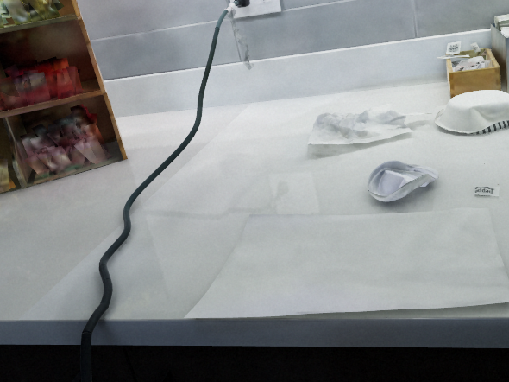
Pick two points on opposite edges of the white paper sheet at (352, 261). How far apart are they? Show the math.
Actual size ≈ 28.0 cm
Edge pixels: (223, 266), (501, 257)
Apparent size = √((501 − 223)² + (266 − 257)²) = 278 px
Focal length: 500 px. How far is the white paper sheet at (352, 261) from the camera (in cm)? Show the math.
Depth = focal length × actual size ÷ apparent size = 500 × 28.0 ÷ 278 = 50.4 cm
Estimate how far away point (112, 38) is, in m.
1.224
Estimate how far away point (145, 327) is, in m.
0.473
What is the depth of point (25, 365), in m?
0.548
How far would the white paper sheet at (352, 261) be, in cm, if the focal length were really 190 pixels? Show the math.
Depth = focal length × actual size ÷ apparent size = 190 × 28.0 ÷ 278 = 19.1 cm
